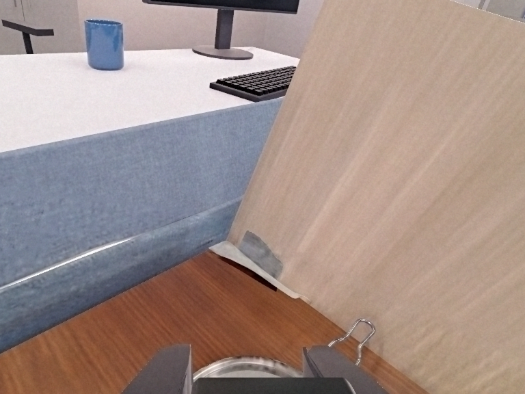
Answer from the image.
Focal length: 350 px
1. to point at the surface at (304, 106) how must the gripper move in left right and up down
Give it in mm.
You'd go 45 mm right and 112 mm up.
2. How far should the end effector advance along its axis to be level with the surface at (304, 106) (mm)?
Something like 115 mm.
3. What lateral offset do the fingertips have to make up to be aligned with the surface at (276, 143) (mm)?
Looks like 30 mm right.
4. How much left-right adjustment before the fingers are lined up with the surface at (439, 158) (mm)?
Probably 104 mm right.
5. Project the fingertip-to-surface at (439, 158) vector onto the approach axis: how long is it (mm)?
62 mm ahead.
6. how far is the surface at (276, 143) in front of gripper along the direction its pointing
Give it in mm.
The surface at (276, 143) is 138 mm ahead.
